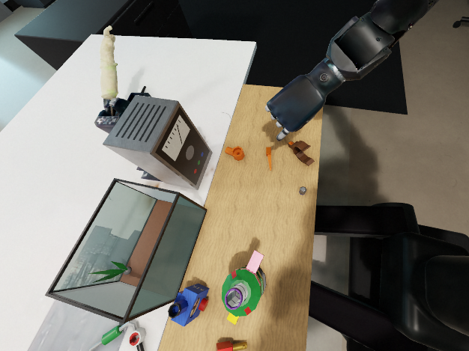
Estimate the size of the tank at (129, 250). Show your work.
True size ≈ 20.8 cm
Edge pixels: (81, 233), (186, 270)
Apparent size = √((186 − 81)² + (270 − 233)²) = 111 px
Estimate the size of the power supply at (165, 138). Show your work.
True size ≈ 23.1 cm
Edge pixels: (123, 112), (207, 164)
Apparent size = √((207 − 123)² + (164 − 112)²) = 99 px
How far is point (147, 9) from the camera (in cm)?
124.8
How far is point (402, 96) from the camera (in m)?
1.551
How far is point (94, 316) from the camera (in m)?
0.421
